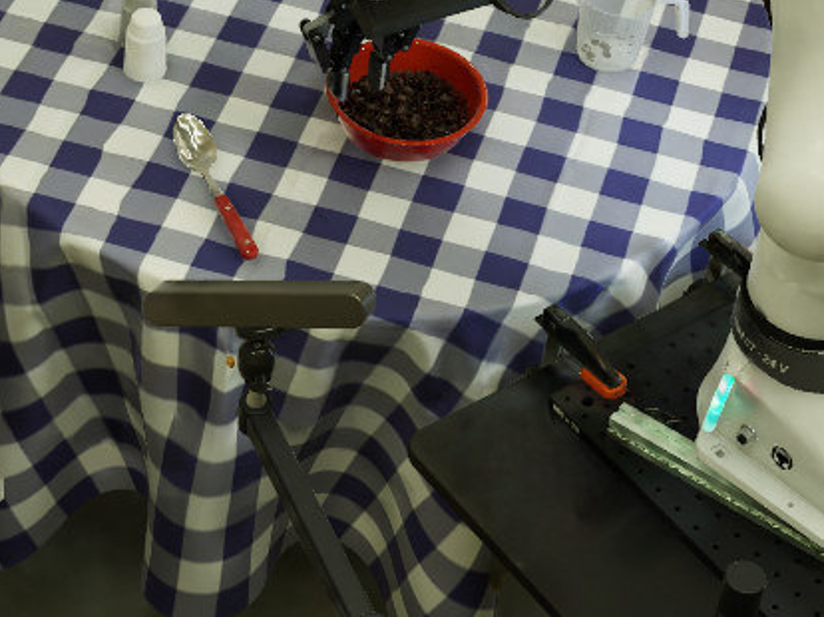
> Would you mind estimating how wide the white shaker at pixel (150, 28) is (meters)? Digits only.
0.04
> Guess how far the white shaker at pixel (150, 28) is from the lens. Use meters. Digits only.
2.53
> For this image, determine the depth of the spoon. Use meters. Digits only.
2.49
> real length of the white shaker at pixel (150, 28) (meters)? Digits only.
0.08
